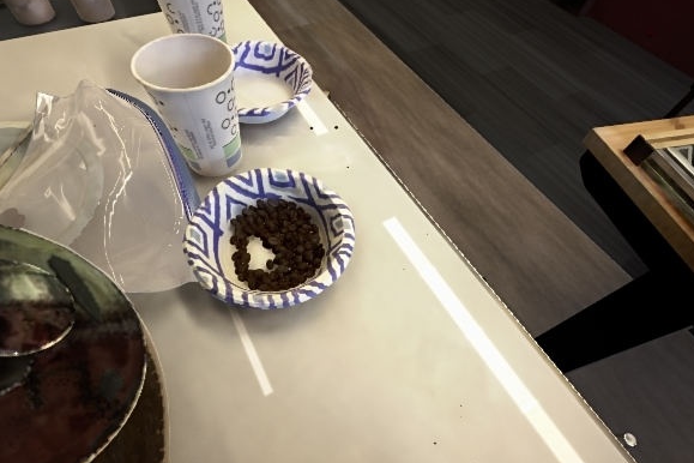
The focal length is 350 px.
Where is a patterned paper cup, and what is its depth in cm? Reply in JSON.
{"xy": [197, 61], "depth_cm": 34.7}
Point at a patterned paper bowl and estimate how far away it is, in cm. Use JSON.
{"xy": [201, 244], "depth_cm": 31.2}
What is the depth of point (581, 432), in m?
0.277
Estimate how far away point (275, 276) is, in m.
0.319
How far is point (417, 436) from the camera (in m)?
0.268
